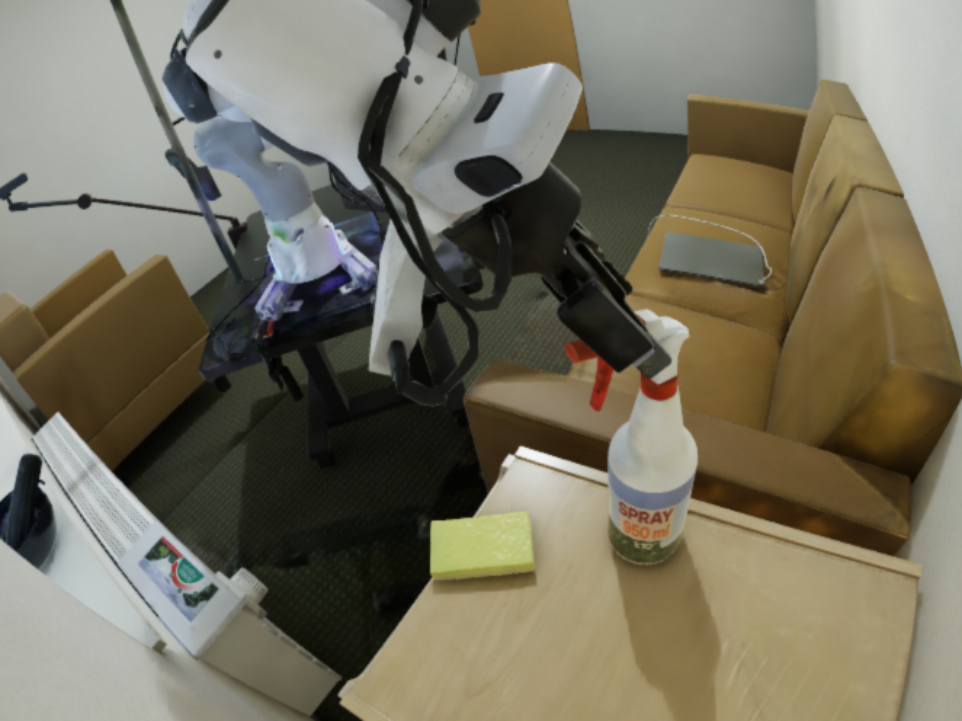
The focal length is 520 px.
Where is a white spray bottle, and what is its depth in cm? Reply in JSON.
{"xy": [653, 529], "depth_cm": 45.5}
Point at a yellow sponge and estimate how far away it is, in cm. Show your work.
Location: (488, 541)
Edges: (430, 551), (531, 541)
Size in the image = √((531 − 430)² + (551 − 541)²) = 101 px
Physical size ≈ 11.6 cm
Distance = focal length × physical size ÷ size in the image = 520 × 11.6 ÷ 101 = 59.7 cm
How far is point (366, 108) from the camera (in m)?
0.220
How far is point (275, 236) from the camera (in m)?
1.004
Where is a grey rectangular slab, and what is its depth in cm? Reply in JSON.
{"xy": [686, 256], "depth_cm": 131.8}
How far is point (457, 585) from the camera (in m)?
0.554
